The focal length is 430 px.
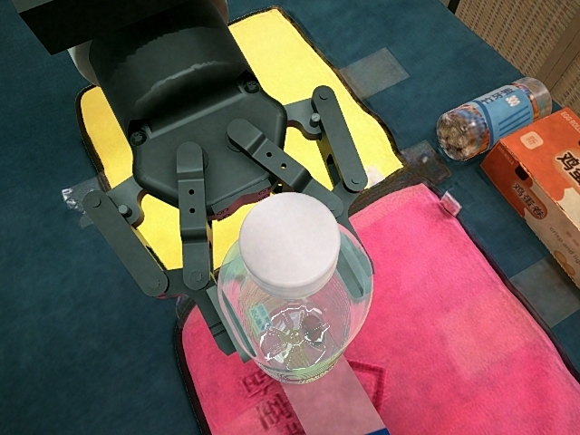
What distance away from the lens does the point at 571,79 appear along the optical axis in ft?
3.48

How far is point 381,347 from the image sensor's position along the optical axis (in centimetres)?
38.5

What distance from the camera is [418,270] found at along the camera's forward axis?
1.362 feet

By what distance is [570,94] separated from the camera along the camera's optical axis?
1.08m

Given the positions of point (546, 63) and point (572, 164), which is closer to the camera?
point (572, 164)

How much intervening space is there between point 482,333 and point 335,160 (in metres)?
0.26

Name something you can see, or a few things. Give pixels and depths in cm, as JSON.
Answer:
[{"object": "cylindrical container", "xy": [478, 130], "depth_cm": 42.5}]

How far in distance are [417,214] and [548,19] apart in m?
0.94

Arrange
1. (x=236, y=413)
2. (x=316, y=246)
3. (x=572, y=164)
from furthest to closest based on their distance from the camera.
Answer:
(x=572, y=164) → (x=236, y=413) → (x=316, y=246)

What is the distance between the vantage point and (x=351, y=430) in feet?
1.03

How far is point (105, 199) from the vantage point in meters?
0.20

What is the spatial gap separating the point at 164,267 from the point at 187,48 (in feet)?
0.35

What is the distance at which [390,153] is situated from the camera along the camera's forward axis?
47.2 cm

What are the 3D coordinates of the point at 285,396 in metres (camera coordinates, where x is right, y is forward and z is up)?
(-0.004, 0.370, -0.153)

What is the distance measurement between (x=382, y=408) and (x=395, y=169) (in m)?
0.24

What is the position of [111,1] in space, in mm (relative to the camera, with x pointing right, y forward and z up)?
(-68, 164, 82)

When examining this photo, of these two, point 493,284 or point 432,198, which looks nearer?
point 493,284

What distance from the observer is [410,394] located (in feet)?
1.20
